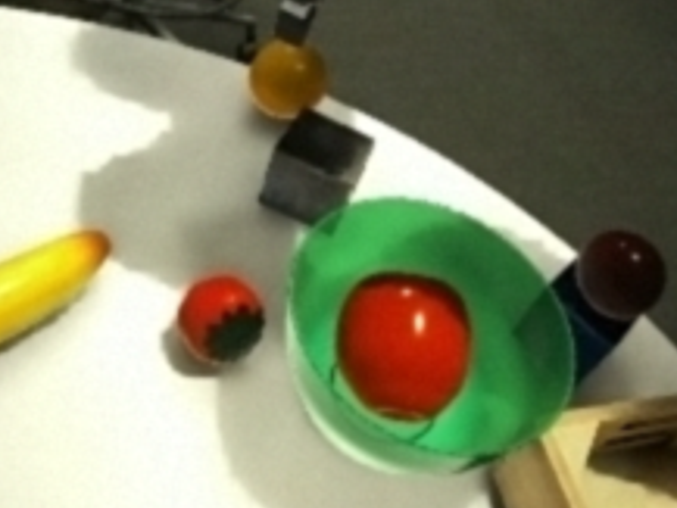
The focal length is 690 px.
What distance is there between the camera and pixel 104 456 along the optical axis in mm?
344

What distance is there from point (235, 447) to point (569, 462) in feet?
0.549

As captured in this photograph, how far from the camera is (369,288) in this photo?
0.364 meters

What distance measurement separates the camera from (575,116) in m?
2.137

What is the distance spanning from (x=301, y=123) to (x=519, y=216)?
200 mm

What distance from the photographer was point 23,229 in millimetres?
409

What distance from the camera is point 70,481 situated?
0.333 meters

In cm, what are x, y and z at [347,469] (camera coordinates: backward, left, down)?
(-37.1, -0.8, 10.9)

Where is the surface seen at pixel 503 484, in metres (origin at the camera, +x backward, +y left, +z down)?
(-0.381, -0.093, 0.123)

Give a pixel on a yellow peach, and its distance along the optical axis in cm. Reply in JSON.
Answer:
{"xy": [291, 70], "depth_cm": 49.8}

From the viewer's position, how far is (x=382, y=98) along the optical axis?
189.2 cm

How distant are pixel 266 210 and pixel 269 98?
9.2 cm

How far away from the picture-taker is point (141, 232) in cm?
43.1

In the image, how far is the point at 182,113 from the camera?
1.666 ft

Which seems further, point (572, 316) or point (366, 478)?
point (572, 316)
